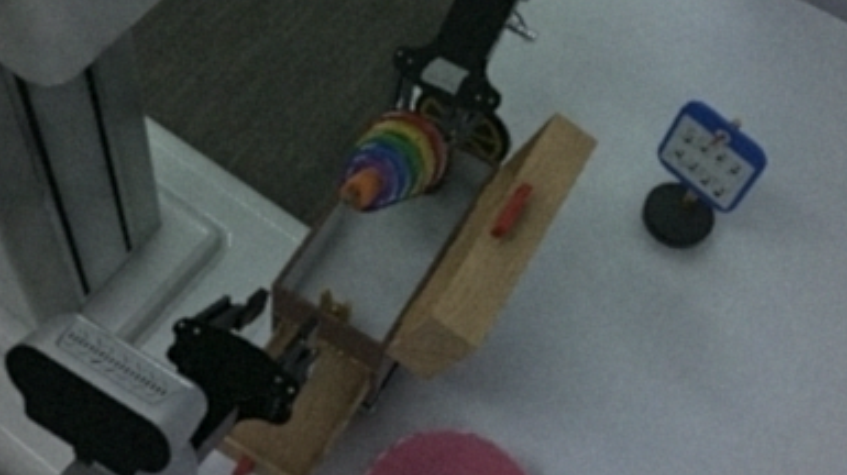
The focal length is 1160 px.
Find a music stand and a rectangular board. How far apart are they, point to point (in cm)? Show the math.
Music stand: pixel (661, 216), depth ~ 112.0 cm
Rectangular board: pixel (691, 135), depth ~ 102.6 cm
Gap in the image plane ~ 7.7 cm
Depth gap = 112.0 - 102.6 = 9.4 cm
Straight-line distance = sqrt(gap in the image plane**2 + depth gap**2) = sqrt(7.7**2 + 9.4**2) = 12.2 cm
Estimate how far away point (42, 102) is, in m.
1.105
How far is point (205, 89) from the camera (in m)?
2.077
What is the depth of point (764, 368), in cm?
106.1
